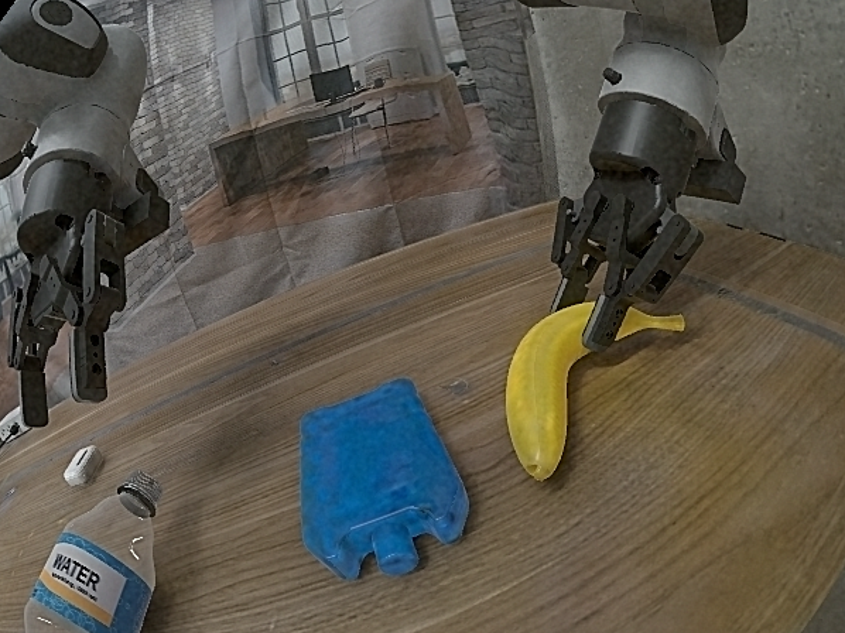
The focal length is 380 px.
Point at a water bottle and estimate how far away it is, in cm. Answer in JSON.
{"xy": [116, 554], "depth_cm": 12.2}
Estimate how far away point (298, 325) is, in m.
0.479
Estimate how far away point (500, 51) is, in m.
0.648
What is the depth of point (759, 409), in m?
0.183
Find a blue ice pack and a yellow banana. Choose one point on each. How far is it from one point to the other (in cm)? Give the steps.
Blue ice pack: pixel (372, 462), depth ≈ 20.1 cm
Yellow banana: pixel (541, 423), depth ≈ 18.3 cm
Offset across the image ≈ 9.4 cm
Depth offset = 20.1 - 18.3 = 1.8 cm
Total distance = sqrt(offset across the image^2 + depth offset^2) = sqrt(9.4^2 + 1.8^2) = 9.6 cm
